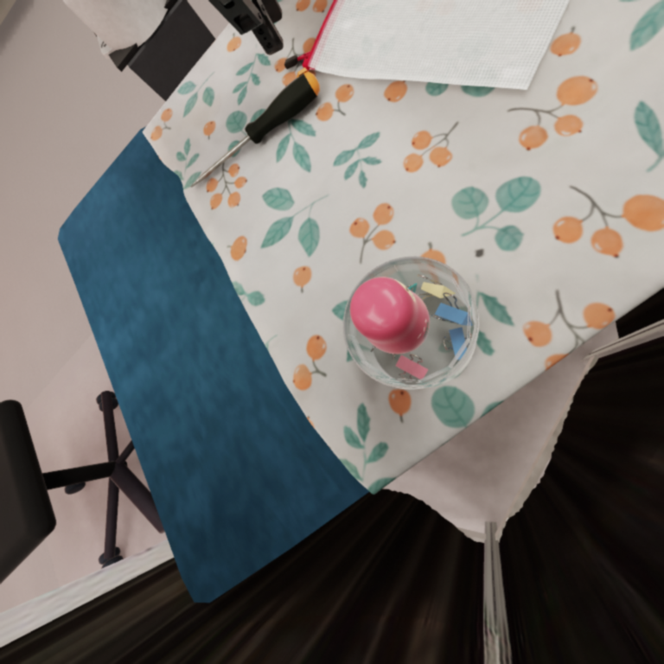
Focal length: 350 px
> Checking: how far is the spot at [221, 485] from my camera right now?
371 mm.
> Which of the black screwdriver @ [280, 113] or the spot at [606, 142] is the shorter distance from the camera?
The spot at [606, 142].
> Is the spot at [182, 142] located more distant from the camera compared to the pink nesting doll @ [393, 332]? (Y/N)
Y.
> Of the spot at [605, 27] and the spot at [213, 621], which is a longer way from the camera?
The spot at [213, 621].
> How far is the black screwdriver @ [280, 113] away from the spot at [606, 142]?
318 mm.
